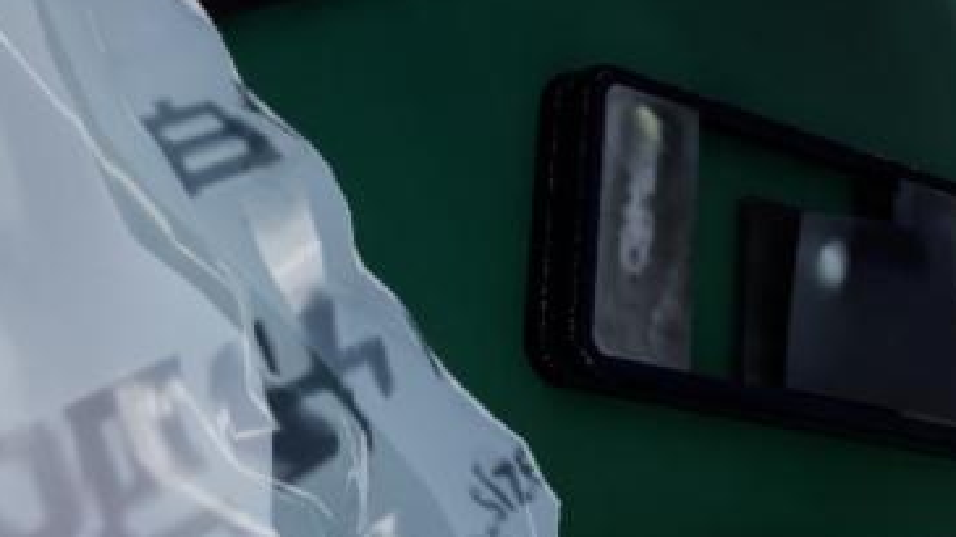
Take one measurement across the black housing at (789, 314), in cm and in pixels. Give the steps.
Actual size: about 7.3 cm
Endpoints: (770, 418), (823, 136)
Size in the image = sqrt((823 - 770)^2 + (418 - 136)^2) = 287 px
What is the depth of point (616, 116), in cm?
33.6
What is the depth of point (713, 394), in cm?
34.1
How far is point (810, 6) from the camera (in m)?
0.401
